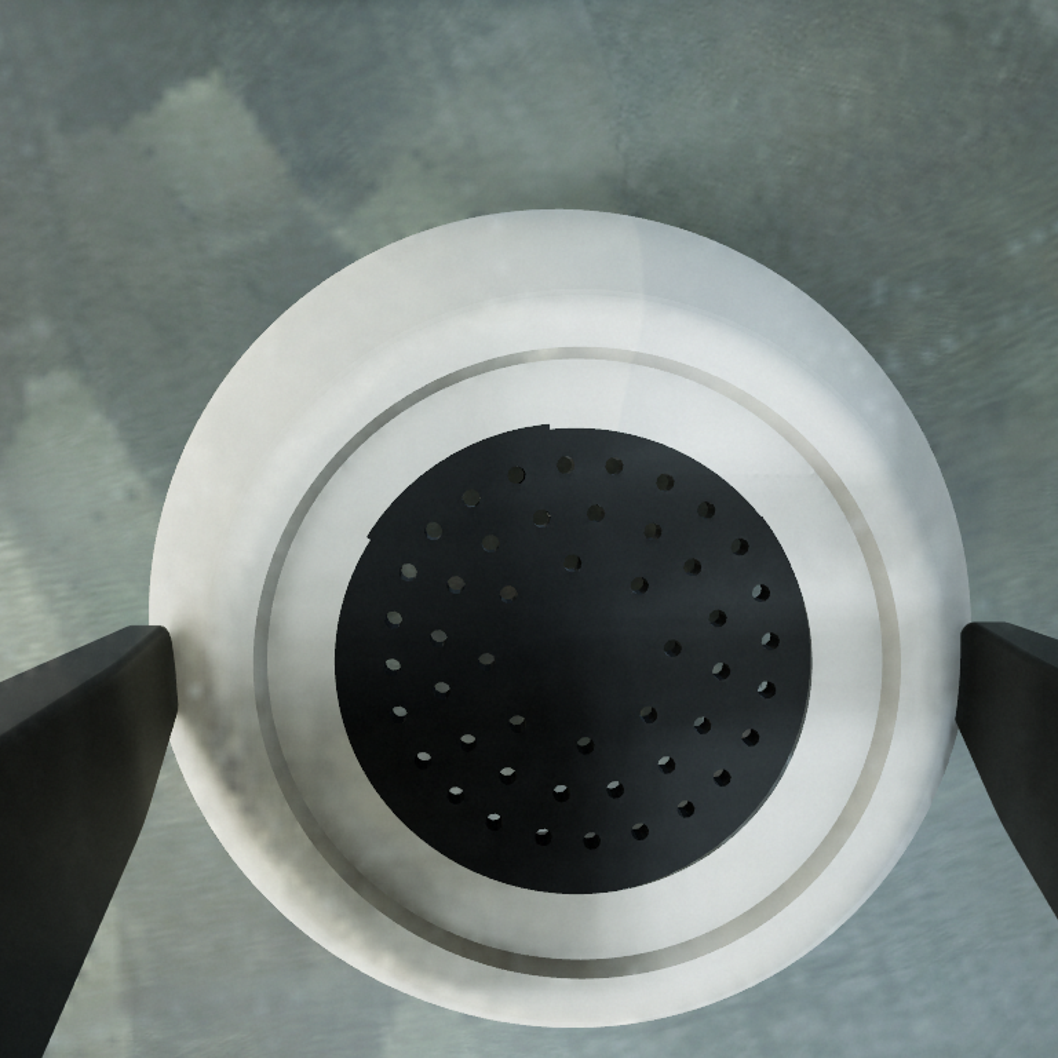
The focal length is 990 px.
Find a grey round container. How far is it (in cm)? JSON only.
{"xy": [387, 378], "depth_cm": 9.6}
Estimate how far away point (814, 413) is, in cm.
9.6
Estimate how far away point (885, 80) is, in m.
0.242
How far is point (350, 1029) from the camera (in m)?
0.238
